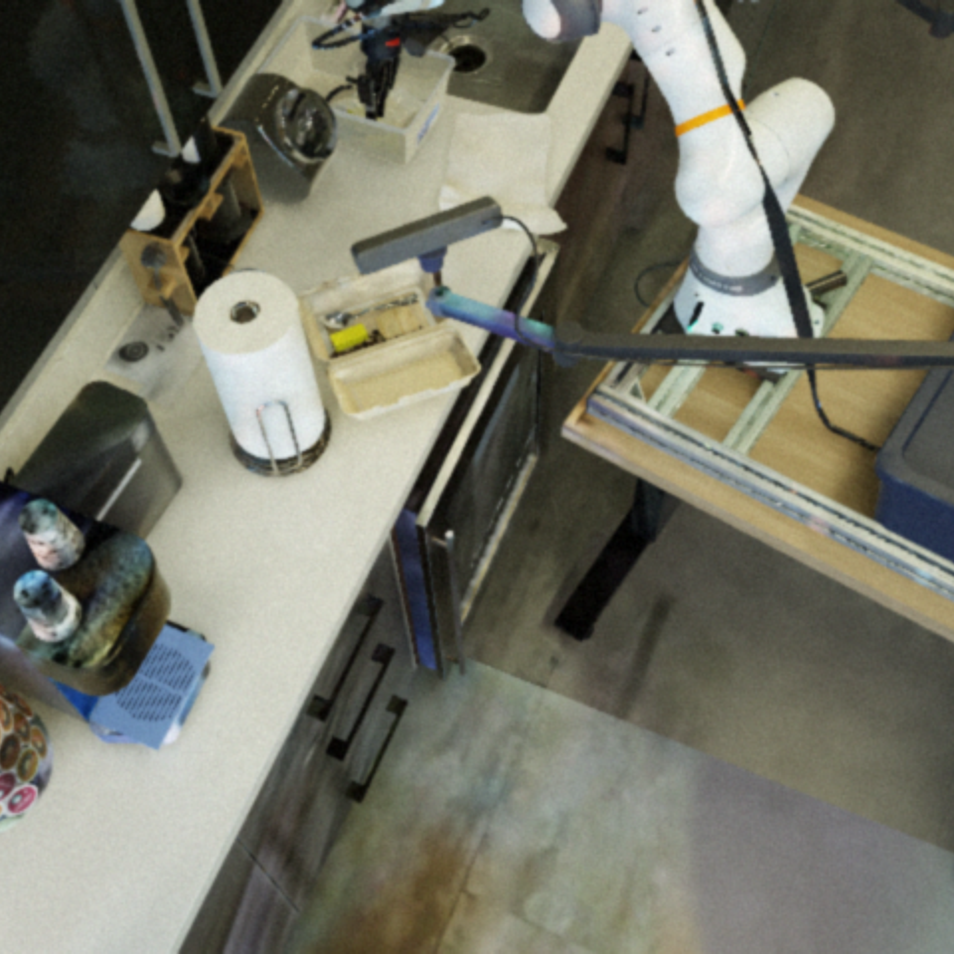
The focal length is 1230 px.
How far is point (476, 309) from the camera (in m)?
1.450
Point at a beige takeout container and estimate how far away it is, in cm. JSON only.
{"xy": [422, 364], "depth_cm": 198.9}
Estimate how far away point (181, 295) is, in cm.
208.3
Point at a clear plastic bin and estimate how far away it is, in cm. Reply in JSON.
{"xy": [396, 150], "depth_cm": 220.2}
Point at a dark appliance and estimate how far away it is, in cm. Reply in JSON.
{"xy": [138, 509], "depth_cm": 187.2}
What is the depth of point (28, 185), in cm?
125.0
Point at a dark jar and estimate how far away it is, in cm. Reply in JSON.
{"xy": [247, 116], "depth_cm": 208.2}
